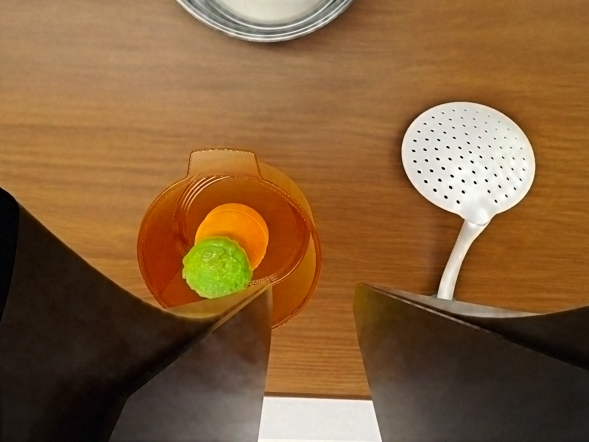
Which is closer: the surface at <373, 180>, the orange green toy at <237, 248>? The orange green toy at <237, 248>.
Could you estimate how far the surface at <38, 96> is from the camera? 17.4 centimeters.
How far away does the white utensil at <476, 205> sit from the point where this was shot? 15.0 centimeters.
